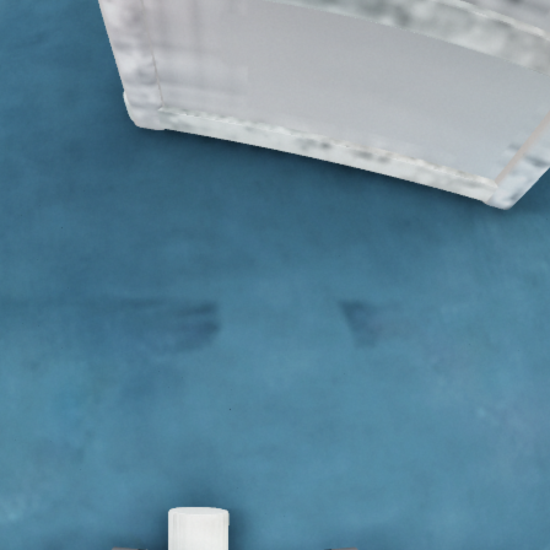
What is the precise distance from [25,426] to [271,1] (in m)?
0.13

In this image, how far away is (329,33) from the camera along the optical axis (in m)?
0.11

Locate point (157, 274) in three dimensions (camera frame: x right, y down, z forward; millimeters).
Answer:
(-34, 0, 140)

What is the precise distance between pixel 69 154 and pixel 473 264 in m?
0.14

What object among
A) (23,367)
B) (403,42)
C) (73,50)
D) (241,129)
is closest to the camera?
(403,42)

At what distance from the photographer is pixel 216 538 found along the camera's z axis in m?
0.10

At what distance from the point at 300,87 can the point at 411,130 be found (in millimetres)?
35

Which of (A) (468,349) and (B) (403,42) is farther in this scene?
(A) (468,349)

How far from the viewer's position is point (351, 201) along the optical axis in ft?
0.50

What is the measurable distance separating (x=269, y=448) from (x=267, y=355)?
0.03 m

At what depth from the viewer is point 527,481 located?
0.13 m

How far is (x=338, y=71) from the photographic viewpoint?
119mm

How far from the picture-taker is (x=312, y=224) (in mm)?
149

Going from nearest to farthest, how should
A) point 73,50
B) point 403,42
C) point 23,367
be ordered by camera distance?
point 403,42 < point 23,367 < point 73,50

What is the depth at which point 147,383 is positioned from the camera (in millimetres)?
128

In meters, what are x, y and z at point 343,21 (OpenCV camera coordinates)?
(0.017, -0.059, 0.103)

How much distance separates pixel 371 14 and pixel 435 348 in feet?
0.31

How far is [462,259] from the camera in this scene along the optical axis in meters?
0.15

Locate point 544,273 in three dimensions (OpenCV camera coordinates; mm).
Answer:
(93, 0, 150)

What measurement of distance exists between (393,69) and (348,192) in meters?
0.05

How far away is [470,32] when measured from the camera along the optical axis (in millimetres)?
94

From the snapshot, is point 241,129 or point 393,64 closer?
point 393,64
